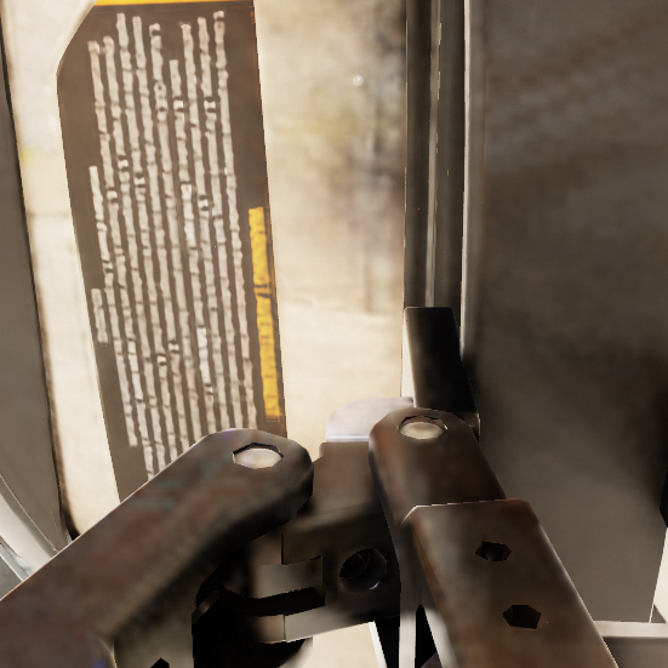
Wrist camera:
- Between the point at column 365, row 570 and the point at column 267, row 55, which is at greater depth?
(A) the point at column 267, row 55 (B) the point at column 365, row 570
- A
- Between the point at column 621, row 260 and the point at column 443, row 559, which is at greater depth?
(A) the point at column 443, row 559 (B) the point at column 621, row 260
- B
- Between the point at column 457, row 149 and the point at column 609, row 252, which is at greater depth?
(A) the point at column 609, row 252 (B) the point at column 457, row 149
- B
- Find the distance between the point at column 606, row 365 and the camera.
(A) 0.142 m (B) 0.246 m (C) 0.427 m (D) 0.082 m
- A
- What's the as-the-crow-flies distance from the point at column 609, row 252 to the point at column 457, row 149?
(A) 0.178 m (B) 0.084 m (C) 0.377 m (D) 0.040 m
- D
